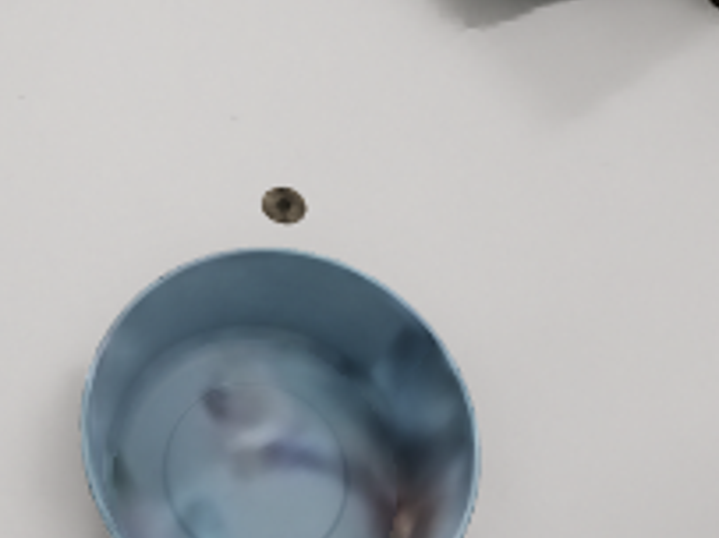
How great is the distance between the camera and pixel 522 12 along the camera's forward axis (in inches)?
16.95

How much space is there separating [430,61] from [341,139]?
0.07m

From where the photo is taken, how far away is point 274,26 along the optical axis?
1.243 ft

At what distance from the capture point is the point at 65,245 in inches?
11.21

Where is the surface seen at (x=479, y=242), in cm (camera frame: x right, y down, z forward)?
(4.4, -1.2, 34.0)

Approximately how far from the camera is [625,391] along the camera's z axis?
320 millimetres

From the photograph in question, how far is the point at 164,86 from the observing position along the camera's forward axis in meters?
0.34

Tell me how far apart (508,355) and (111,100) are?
0.20 meters

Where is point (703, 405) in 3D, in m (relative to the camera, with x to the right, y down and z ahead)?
(0.123, 0.052, 0.327)

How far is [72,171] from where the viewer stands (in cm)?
30.3

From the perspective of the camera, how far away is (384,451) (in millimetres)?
274

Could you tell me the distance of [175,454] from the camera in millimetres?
251
